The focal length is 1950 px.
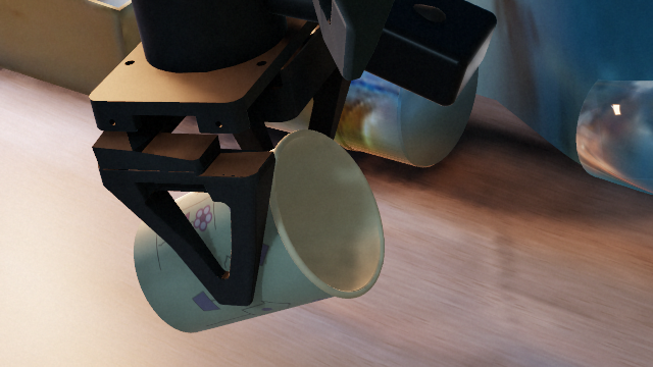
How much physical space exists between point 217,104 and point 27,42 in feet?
1.387

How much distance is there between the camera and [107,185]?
0.745 m

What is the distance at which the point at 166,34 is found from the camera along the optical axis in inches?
28.81

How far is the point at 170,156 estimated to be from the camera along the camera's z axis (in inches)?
28.71

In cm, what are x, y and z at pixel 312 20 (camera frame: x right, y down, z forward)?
(-0.5, -6.1, 73.2)

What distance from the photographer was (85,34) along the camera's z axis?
1072mm

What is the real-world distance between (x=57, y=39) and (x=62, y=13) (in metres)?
0.020

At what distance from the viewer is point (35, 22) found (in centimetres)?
109.5

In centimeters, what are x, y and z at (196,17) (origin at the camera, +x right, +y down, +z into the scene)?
(-4.8, -6.2, 72.5)

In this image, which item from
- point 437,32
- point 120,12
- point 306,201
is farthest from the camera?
point 120,12

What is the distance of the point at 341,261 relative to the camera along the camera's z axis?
0.814 m

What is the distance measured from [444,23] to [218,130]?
91 mm

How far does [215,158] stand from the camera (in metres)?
0.735

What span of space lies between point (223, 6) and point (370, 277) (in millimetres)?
137

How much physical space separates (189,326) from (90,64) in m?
0.308

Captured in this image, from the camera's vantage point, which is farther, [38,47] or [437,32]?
[38,47]

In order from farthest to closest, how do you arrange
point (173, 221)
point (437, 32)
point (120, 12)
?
point (120, 12) > point (173, 221) > point (437, 32)

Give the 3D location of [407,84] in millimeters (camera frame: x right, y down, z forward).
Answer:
(30, -36, 711)

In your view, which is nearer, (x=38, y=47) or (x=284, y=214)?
(x=284, y=214)

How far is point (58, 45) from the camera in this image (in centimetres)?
109.2

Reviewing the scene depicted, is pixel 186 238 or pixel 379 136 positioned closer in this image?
pixel 186 238

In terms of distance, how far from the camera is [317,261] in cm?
82.2
